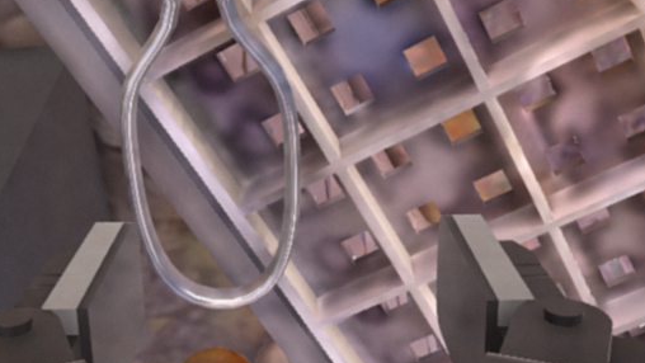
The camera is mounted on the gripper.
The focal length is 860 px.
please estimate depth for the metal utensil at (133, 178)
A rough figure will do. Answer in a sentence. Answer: The metal utensil at (133, 178) appears at a camera distance of 20 centimetres.
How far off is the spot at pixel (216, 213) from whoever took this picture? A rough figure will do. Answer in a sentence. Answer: The spot at pixel (216, 213) has a depth from the camera of 23 centimetres.
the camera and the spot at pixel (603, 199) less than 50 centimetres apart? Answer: Yep.
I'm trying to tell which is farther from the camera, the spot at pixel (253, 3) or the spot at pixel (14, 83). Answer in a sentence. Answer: Of the two, the spot at pixel (253, 3) and the spot at pixel (14, 83), the farther is the spot at pixel (14, 83).
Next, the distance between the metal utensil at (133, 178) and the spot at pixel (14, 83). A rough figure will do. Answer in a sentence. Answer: Measured point to point, the metal utensil at (133, 178) and the spot at pixel (14, 83) are 28 centimetres apart.
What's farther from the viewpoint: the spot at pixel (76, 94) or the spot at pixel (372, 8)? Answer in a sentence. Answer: Between the spot at pixel (76, 94) and the spot at pixel (372, 8), the object deeper in the scene is the spot at pixel (76, 94).
